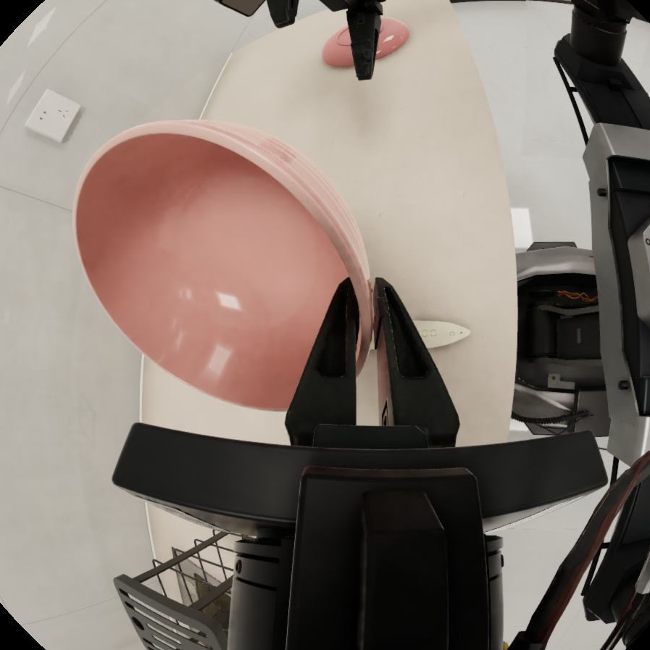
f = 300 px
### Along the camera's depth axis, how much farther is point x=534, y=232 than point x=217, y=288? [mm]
~704 mm.

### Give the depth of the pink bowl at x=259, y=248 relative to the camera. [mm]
~169 mm.

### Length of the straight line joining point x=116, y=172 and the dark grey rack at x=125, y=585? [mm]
~311 mm.

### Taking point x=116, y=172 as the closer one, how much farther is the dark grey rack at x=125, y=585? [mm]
~54 mm.

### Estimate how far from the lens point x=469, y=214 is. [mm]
~272 mm.

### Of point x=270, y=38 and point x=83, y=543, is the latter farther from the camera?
No.

